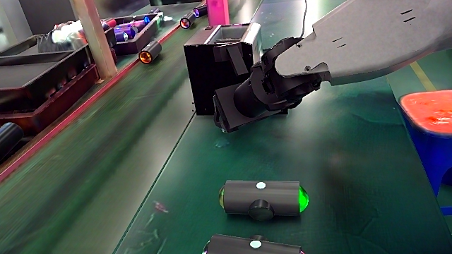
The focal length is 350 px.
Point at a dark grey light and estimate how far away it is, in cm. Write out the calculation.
Pixel: (271, 195)
Opposite edges: (218, 200), (307, 200)
Apparent span = 307 - 218 = 89 px
True span: about 11.3 cm
Depth = focal length * true span / apparent span = 350 * 11.3 / 89 = 44.4 cm
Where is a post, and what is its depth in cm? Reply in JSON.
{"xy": [109, 65], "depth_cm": 96.4}
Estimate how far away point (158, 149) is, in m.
0.633
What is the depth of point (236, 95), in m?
0.540
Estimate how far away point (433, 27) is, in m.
0.373
